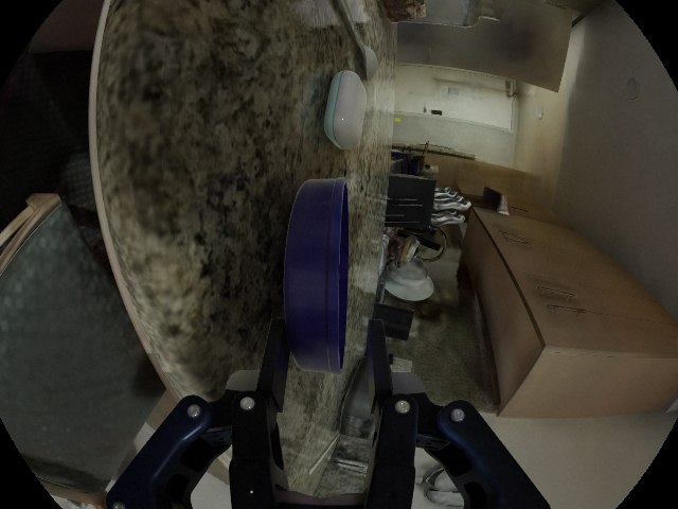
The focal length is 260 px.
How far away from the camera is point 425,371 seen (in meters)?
0.79

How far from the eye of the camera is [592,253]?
1070 mm

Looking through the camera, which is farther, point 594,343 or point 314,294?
point 594,343

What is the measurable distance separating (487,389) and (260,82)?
0.97 metres

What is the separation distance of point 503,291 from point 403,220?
60.4 centimetres

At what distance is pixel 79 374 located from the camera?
21.7 cm

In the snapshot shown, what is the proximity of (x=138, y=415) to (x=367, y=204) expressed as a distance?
0.58m

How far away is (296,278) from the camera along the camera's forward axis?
0.328 feet

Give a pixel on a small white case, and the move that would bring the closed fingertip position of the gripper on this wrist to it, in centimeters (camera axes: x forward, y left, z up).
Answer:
(350, 125), offset (4.6, -1.2, 12.5)

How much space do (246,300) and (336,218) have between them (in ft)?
0.21

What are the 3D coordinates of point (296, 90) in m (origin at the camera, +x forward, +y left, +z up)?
(0.127, 0.025, 0.094)

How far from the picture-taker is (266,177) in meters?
0.12

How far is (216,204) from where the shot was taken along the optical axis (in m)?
0.09

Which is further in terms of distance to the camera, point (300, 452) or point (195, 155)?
point (300, 452)

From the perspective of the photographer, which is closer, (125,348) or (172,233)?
(172,233)

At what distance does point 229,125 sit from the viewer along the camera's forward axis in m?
0.09

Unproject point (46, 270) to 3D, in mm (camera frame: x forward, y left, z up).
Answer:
(181, 386, -22)

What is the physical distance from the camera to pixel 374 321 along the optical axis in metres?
0.11
